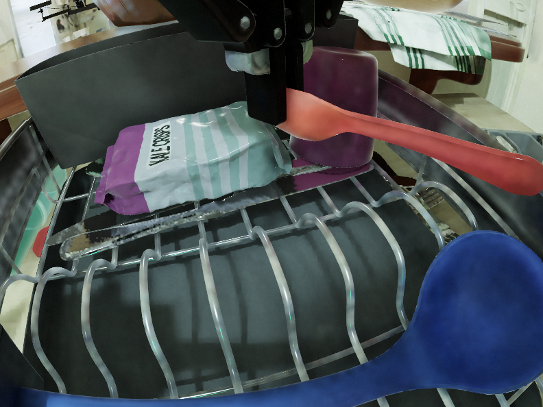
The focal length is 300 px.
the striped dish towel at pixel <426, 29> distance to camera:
0.312 meters.
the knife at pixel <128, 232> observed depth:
0.181 meters.
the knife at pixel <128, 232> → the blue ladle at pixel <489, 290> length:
0.222 meters.
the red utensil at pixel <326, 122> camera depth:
0.138 meters.
